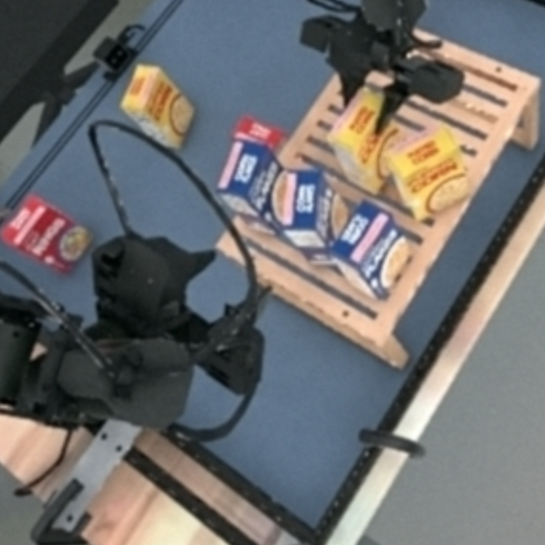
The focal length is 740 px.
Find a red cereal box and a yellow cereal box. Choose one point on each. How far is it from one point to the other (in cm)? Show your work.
Red cereal box: at (44, 223), depth: about 108.8 cm
Yellow cereal box: at (359, 168), depth: about 86.5 cm
Offset in the image plane: about 47.7 cm
Depth offset = 108.8 - 86.5 = 22.3 cm
Distance = sqrt(offset in the image plane^2 + depth offset^2) = sqrt(47.7^2 + 22.3^2) = 52.7 cm
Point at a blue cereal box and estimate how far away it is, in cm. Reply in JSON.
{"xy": [374, 241], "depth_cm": 77.4}
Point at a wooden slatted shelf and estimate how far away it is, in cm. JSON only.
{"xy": [507, 80], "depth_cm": 96.1}
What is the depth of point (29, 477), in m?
1.052
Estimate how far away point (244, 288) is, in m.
1.102
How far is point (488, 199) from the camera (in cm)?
108.4
